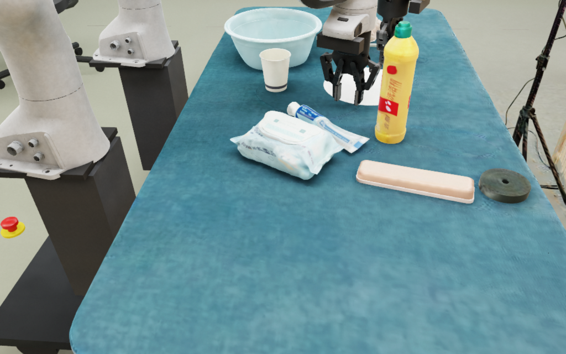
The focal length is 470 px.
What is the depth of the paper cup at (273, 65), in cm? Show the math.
Physical size ≈ 10.5 cm
Opposite edges: (270, 91), (276, 48)
Apparent size = √((276 - 270)² + (91 - 48)²) = 43 px
Distance = focal length · physical size / apparent size = 470 · 10.5 / 43 = 114.8 cm
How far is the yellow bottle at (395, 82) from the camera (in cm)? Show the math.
Physical size ≈ 20.8 cm
Opposite edges: (386, 143), (403, 38)
Apparent size = √((403 - 386)² + (143 - 38)²) = 106 px
Distance = focal length · physical size / apparent size = 470 · 20.8 / 106 = 92.2 cm
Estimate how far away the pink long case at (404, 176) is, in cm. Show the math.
Physical size ≈ 19.6 cm
Opposite edges: (358, 168), (474, 189)
Apparent size = √((474 - 358)² + (189 - 168)²) = 118 px
Distance = focal length · physical size / apparent size = 470 · 19.6 / 118 = 78.1 cm
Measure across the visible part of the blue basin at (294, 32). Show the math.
Physical size ≈ 21.3 cm
Opposite edges: (233, 41), (315, 34)
Apparent size = √((315 - 233)² + (41 - 34)²) = 82 px
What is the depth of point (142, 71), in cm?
129.8
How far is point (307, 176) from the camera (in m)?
0.83
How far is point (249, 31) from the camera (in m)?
1.35
